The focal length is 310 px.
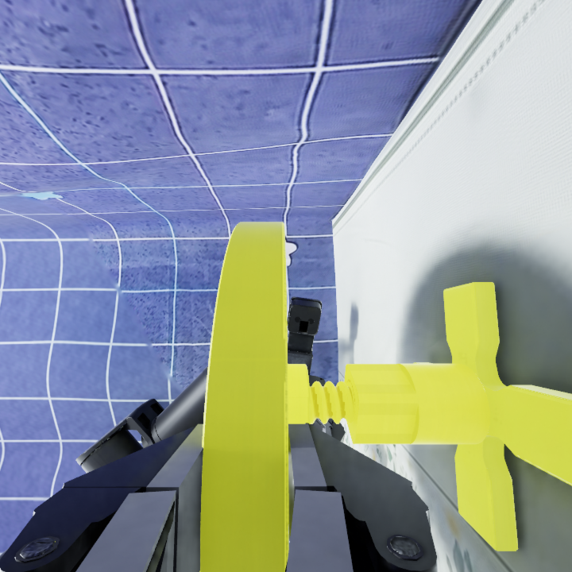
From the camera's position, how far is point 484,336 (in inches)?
6.27

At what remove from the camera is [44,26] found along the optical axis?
0.573ft

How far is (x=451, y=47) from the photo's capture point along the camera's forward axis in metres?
0.204

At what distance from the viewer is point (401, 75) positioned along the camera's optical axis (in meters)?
0.224

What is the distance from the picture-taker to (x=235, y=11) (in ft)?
0.558

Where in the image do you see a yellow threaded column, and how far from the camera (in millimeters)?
(382, 392), 151 millimeters

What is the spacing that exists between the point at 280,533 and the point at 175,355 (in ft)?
1.797

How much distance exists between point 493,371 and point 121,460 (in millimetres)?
172

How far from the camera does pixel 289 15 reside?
0.572 ft

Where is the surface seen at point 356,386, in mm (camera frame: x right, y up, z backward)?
(35, -51, -155)

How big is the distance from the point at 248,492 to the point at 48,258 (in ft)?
2.348

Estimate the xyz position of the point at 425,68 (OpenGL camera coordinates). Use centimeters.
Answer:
(9.8, 15.3, -22.0)

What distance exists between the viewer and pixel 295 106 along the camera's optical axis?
240mm

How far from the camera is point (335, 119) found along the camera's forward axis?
0.267 meters

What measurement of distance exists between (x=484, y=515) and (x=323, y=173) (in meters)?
0.358

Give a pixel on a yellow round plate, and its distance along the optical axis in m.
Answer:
[244, 330], 0.085 m

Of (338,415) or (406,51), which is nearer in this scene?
(338,415)

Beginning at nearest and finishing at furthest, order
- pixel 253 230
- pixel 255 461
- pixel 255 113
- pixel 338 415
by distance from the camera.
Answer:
pixel 255 461 → pixel 253 230 → pixel 338 415 → pixel 255 113

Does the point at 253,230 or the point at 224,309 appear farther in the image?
the point at 253,230
